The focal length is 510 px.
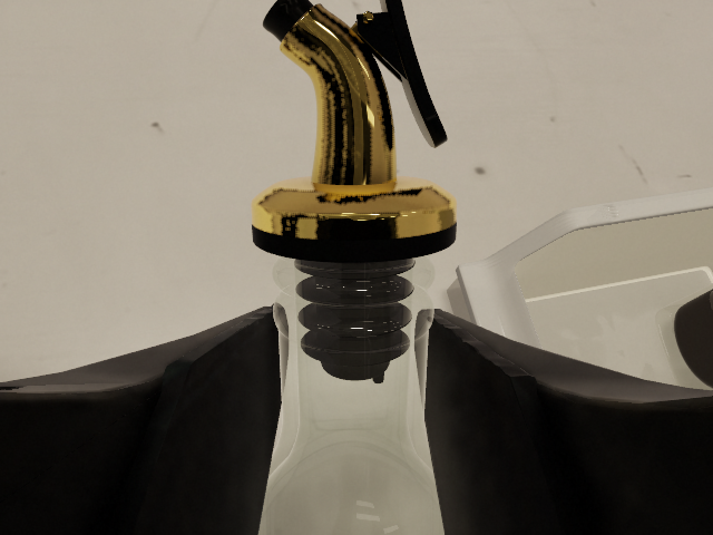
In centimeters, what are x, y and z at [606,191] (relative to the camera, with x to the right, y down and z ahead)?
(16.7, -5.1, 33.8)

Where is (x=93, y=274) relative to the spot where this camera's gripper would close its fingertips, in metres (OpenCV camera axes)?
(-0.143, -0.002, 0.167)

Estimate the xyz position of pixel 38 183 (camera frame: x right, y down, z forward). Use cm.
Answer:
(-18.5, -4.9, 29.5)

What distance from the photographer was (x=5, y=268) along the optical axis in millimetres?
273

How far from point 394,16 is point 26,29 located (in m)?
0.363

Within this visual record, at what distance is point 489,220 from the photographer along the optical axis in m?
0.319

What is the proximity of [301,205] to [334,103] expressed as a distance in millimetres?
18

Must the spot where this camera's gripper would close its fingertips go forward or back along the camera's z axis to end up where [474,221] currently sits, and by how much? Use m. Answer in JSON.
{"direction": "forward", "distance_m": 0.207}

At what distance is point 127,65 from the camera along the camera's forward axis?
335mm

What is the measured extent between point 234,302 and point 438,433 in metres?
0.205

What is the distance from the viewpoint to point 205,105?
1.080 feet

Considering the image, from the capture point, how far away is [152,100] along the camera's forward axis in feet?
1.069

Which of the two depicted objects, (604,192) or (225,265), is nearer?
(225,265)

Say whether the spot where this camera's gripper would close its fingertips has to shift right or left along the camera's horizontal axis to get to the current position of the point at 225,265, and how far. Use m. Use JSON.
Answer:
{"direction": "left", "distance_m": 0.074}

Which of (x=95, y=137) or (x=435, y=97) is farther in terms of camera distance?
(x=435, y=97)

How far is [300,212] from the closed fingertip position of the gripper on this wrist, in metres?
0.039

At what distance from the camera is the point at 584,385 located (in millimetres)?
50

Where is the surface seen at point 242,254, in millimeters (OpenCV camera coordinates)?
(-66, -7, 292)

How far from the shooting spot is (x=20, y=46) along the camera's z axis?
0.331 meters

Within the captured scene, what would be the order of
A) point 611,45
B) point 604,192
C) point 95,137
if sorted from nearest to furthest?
1. point 95,137
2. point 604,192
3. point 611,45

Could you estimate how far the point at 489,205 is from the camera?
0.324 m

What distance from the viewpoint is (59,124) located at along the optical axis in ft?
1.022

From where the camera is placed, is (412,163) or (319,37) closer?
(319,37)

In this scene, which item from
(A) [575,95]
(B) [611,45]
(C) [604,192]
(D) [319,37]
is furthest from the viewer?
(B) [611,45]

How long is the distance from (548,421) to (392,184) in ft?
0.154

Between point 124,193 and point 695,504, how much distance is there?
317 mm

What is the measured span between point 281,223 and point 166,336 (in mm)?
215
